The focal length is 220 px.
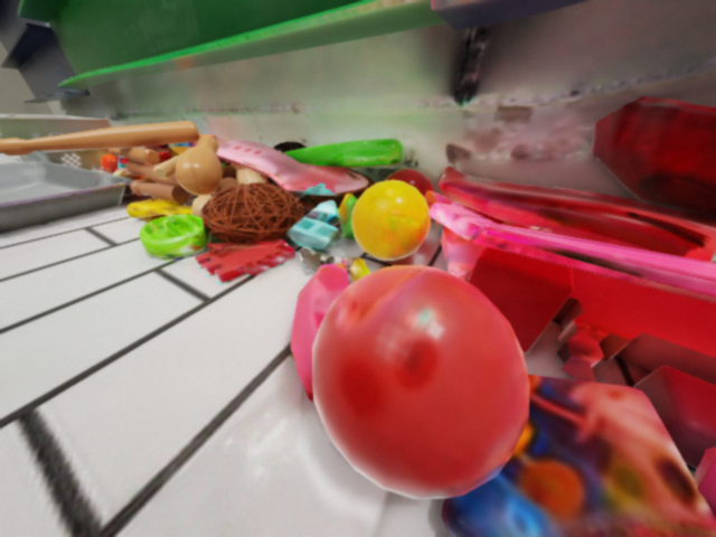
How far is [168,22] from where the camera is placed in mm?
300

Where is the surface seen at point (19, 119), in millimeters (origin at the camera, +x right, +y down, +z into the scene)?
(-495, -218, 322)

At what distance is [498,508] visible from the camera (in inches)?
2.41

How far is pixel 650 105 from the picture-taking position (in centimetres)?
12.1

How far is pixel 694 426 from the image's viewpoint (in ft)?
0.251

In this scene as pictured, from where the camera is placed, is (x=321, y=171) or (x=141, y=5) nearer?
(x=321, y=171)

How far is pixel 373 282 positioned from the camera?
0.212 ft

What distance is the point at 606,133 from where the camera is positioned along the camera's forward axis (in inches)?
5.88

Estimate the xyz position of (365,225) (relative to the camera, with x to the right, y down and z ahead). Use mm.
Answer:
(5, -32, 162)

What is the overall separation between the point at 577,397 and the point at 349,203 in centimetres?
19.8

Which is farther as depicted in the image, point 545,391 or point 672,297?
point 672,297

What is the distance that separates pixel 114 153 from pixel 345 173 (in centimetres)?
28.7

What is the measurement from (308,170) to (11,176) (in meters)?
0.456

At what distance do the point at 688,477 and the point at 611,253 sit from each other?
73 mm

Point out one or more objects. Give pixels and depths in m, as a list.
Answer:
- light tan wooden toy (205, 167): 0.218 m
- red ball (418, 394): 0.045 m
- yellow ball (395, 224): 0.154 m
- grey tray (73, 195): 0.230 m

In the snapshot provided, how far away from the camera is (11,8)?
2.162ft

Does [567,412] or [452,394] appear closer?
[452,394]

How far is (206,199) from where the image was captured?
0.715 feet
